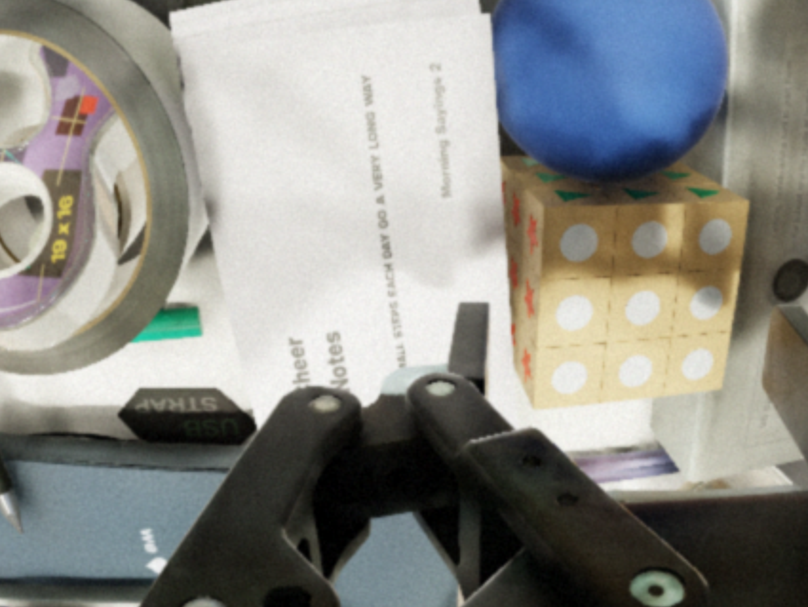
Operator: Suppose you drive the end effector forward by 2 centimetres. Would you still come up short of the point at 710,183?
a. No b. Yes
Robot: b
Operator: what's the in-plane offset to the point at 120,569 from the tool tip's line
a. right by 16.1 centimetres; down by 10.2 centimetres b. left by 16.1 centimetres; up by 10.2 centimetres c. right by 16.1 centimetres; up by 10.2 centimetres d. left by 16.1 centimetres; down by 10.2 centimetres
Robot: d
Operator: I need the distance between the fingertips and the blue ball.
a. 15.6 centimetres b. 7.2 centimetres
Robot: b
Operator: on the wrist cam picture how far up or down is the point at 710,183 from where the fingers aim
a. up by 2.5 centimetres b. down by 2.5 centimetres
Robot: a
Operator: In image terms, is the point at 710,183 left of the end effector?
a. Yes b. No
Robot: b
Operator: Along the approach vector, what's the offset from the TCP to the point at 120,569, in centimeters?
Robot: 0.8 centimetres
